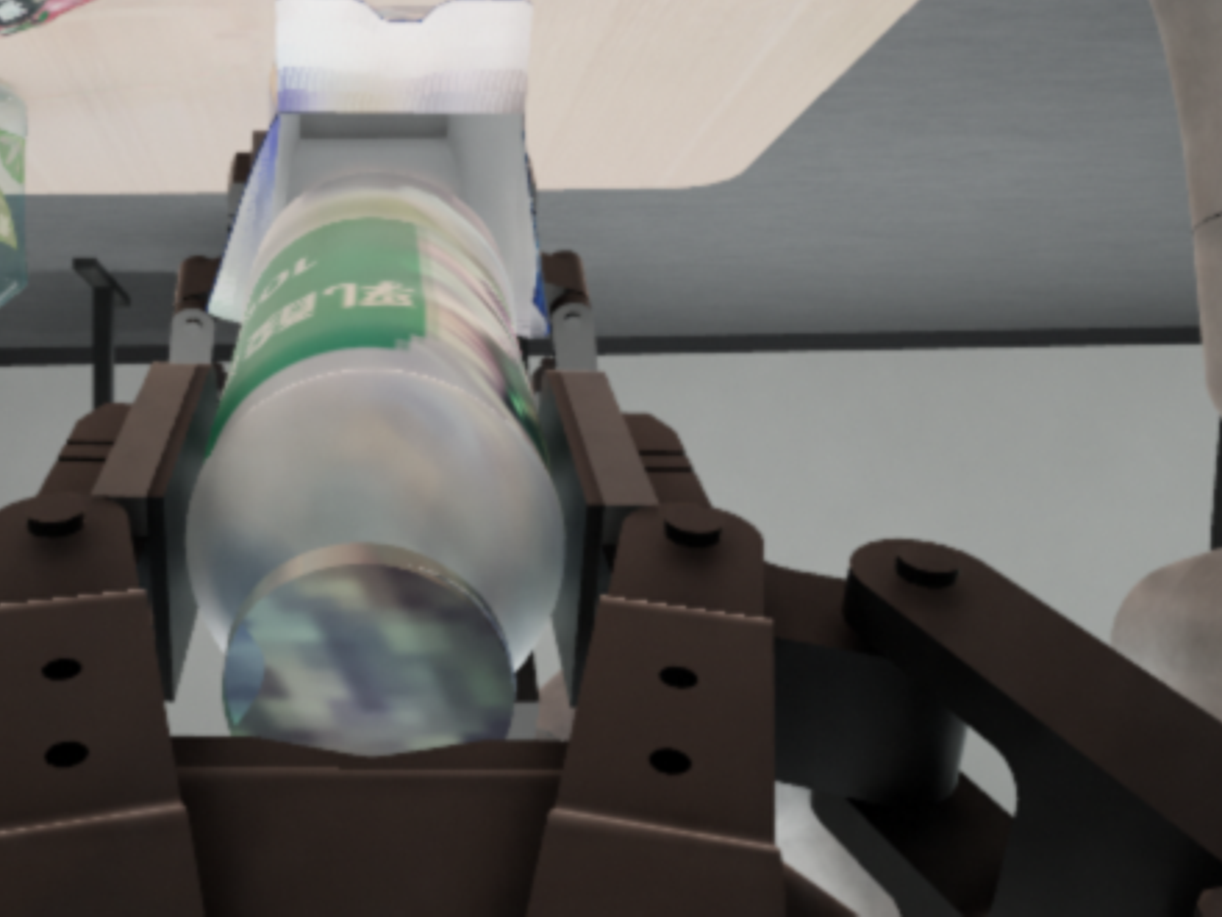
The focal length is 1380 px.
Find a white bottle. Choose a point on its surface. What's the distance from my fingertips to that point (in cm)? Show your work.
Where the fingertips would meet: pixel (378, 464), depth ≈ 15.7 cm
White bottle: pixel (365, 534), depth ≈ 11.9 cm
Forward = object depth - fingertip depth = 11.9 - 15.7 = -3.8 cm
Right of the fingertips ≈ 0.0 cm
Down from the fingertips ≈ 0.5 cm
Distance = sqrt(forward^2 + right^2 + down^2) = sqrt((-3.8)^2 + 0.0^2 + 0.5^2) = 3.8 cm
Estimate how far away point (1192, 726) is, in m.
0.094
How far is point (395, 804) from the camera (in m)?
0.086
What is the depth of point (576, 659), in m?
0.131
